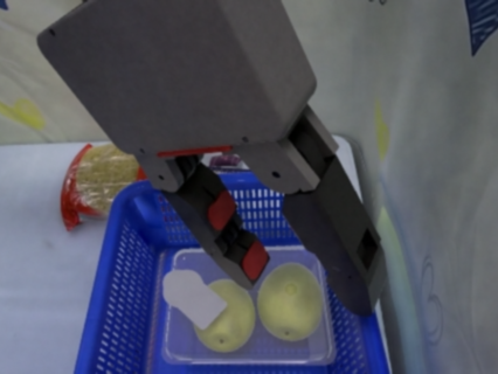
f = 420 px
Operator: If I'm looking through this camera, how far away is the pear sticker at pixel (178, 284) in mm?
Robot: Somewhere near 444 millimetres.
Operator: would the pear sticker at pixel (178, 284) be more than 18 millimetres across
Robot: yes
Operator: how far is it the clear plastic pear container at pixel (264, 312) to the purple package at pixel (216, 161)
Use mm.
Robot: 296 millimetres or so.
